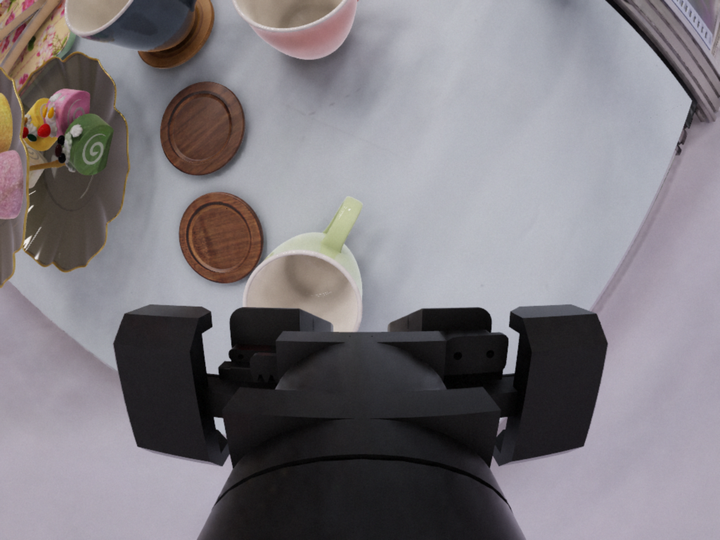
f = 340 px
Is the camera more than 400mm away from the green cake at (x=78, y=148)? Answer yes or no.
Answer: No.
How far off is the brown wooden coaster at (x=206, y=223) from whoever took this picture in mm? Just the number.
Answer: 308
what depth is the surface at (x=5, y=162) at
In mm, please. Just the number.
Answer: 149
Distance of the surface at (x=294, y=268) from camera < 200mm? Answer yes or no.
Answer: No.
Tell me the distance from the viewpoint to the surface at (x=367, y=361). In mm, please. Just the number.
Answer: 78
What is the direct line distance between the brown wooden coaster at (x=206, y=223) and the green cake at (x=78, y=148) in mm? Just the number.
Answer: 157
